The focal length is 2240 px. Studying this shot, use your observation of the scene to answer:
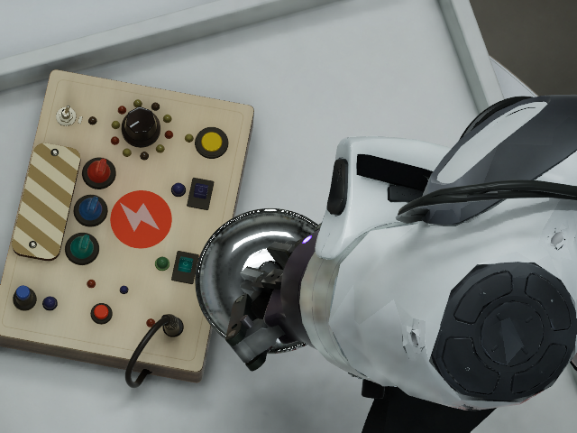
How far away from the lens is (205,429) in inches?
58.95

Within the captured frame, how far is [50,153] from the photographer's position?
1522 millimetres

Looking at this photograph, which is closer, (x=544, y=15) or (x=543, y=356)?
(x=543, y=356)

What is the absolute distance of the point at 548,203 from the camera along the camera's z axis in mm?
1093

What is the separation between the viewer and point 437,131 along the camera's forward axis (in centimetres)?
157.8

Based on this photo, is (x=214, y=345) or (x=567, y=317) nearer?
(x=567, y=317)

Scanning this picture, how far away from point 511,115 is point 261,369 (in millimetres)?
413

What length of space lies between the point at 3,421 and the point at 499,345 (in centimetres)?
52.5

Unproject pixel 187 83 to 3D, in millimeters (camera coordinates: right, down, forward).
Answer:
(-71, -94, 1579)

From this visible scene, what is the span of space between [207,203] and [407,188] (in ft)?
1.123

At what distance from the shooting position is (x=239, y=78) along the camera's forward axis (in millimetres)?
1583

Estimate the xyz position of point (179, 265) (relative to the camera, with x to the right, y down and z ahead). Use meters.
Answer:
(-0.073, 0.033, 1.501)

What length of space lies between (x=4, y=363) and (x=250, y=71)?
10.69 inches

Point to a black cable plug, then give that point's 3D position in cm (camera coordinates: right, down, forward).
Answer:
(171, 329), at (-7.7, 7.4, 147.2)

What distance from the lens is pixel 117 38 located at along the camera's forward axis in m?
1.561

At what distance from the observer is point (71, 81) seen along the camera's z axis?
1.545 metres

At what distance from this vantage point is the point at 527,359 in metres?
1.068
